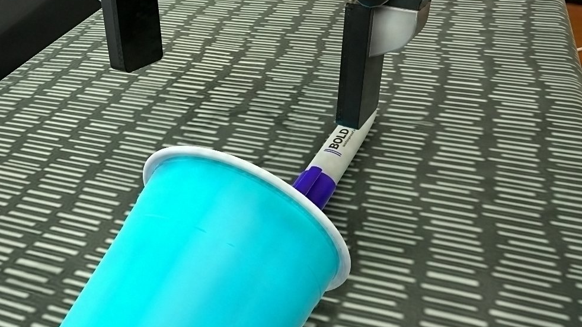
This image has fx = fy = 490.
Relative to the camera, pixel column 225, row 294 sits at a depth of 6in.
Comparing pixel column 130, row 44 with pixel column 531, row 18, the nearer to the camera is pixel column 130, row 44.
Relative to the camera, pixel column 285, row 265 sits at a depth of 7in.
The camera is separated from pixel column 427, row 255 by 10in.
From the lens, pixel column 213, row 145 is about 13in away.
